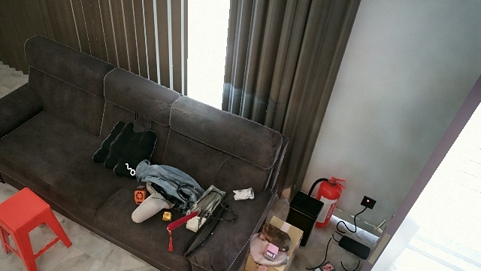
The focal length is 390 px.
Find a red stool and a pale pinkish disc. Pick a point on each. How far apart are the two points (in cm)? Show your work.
Red stool: pixel (30, 209), depth: about 241.5 cm
Pale pinkish disc: pixel (258, 246), depth: about 239.3 cm
Offset across the image: about 142.4 cm
Depth offset = 241.5 - 239.3 = 2.2 cm
Straight-line distance = sqrt(offset across the image^2 + depth offset^2) = sqrt(142.4^2 + 2.2^2) = 142.4 cm
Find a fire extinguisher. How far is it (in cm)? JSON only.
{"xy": [329, 187], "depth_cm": 281.2}
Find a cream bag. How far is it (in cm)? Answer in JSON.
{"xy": [195, 220], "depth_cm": 234.5}
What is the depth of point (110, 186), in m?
2.608
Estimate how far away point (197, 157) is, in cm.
264.4
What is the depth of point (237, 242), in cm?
225.4
